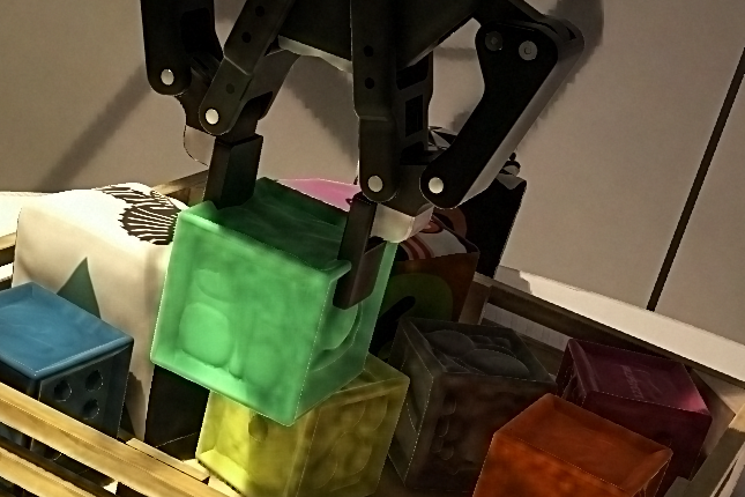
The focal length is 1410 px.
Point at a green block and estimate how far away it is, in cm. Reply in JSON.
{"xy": [260, 306], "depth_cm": 43.5}
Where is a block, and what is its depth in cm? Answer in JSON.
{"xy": [546, 464], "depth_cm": 51.1}
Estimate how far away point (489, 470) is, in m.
0.524
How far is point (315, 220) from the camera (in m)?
0.462
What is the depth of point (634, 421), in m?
0.588
